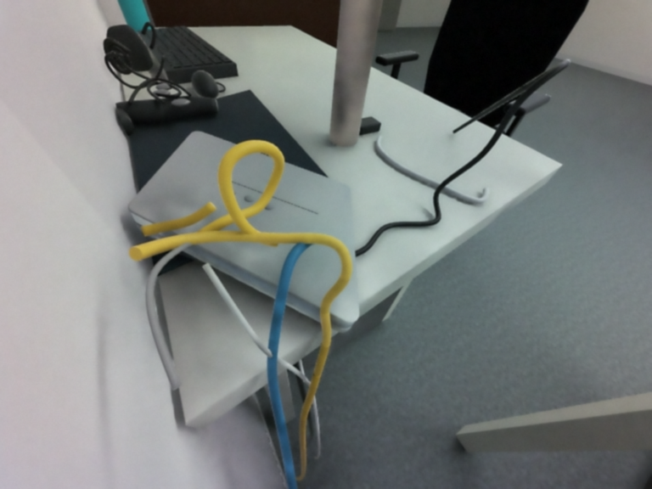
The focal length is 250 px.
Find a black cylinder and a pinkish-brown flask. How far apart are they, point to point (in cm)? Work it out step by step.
Black cylinder: pixel (166, 109), depth ≈ 37.8 cm
Pinkish-brown flask: pixel (351, 98), depth ≈ 33.9 cm
Offset across the image ≈ 27.8 cm
Depth offset = 37.8 - 33.9 = 3.9 cm
Straight-line distance = √(offset across the image² + depth offset²) = √(27.8² + 3.9²) = 28.1 cm
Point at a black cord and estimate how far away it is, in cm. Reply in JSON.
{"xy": [531, 88], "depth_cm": 21.4}
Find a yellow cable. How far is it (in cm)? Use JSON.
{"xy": [207, 237], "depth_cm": 14.8}
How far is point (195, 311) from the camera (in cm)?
20.4
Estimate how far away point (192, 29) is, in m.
0.822
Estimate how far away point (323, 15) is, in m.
1.069
